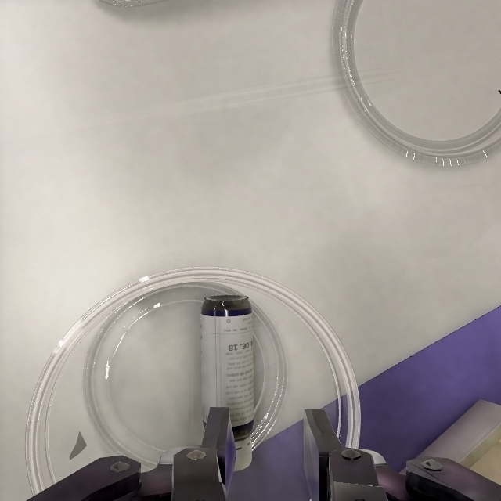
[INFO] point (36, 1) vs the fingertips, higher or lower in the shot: Higher.
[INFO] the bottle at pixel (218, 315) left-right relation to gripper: Left.
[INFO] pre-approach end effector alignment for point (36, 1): 102 mm to the left, 174 mm up.
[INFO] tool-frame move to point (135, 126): 60 mm to the left, 120 mm up, 67 mm forward.
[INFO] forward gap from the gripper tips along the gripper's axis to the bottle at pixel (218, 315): 51 mm.
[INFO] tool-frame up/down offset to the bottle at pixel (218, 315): 34 mm up.
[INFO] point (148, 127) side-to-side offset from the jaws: 55 mm to the left.
